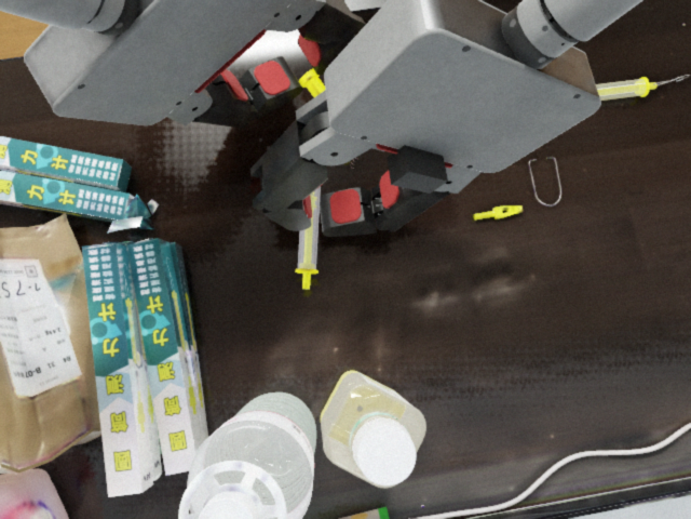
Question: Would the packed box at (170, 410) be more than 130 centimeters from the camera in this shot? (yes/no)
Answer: no

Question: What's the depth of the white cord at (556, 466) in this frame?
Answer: 63.3 centimeters

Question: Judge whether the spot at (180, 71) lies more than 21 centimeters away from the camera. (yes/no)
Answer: yes

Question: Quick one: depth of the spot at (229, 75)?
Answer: 57.5 centimeters

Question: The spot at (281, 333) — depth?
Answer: 64.3 centimeters

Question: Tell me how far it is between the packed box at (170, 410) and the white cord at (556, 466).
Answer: 39.9 centimeters

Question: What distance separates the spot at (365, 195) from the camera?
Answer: 60.6 centimeters

